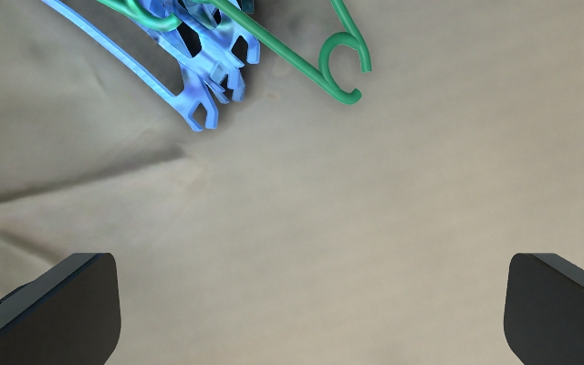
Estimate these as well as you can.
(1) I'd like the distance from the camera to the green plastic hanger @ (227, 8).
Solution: 9.3 inches
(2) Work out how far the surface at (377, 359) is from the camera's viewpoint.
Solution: 13.4 inches
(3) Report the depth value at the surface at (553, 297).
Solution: 2.9 inches
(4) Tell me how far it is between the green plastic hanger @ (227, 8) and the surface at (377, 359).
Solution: 11.6 inches
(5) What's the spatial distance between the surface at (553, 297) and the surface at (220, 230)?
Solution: 10.6 inches
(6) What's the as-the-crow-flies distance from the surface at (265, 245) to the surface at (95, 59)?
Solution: 7.5 inches
